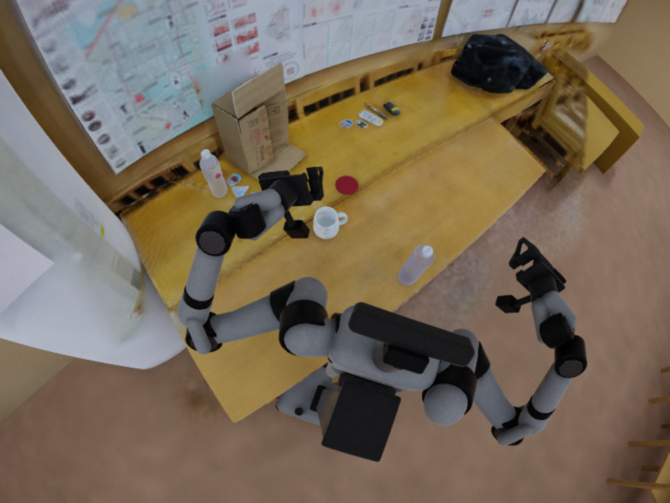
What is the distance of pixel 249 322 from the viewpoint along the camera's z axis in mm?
656

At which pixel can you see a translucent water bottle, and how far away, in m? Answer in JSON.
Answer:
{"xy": [406, 279], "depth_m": 1.061}

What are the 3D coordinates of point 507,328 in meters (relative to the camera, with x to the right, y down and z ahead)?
(1.126, 0.505, 1.844)

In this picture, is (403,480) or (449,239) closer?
(449,239)

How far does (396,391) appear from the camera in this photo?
617mm

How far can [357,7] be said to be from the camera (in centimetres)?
103.6

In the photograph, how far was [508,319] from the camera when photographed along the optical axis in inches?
73.67

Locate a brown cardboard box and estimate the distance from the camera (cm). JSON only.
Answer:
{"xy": [242, 113], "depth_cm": 93.1}

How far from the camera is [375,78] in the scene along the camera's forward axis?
1467 millimetres

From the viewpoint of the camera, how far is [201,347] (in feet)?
2.083

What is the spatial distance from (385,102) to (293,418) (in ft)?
5.588

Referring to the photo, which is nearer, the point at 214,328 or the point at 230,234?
the point at 230,234

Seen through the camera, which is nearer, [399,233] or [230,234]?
[230,234]

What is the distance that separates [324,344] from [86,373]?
1.942 m

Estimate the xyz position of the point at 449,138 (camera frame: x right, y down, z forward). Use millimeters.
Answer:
(548, -540, 1399)

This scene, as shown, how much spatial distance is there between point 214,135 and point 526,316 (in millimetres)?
2136

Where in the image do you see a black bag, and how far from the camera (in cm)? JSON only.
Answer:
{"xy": [501, 66], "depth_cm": 138.7}

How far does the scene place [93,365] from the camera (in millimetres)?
1539

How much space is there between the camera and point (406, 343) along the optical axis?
1.291 feet

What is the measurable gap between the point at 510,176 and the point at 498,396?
45.48 inches

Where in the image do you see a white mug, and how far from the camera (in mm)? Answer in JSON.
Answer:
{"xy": [329, 223], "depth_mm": 1186}
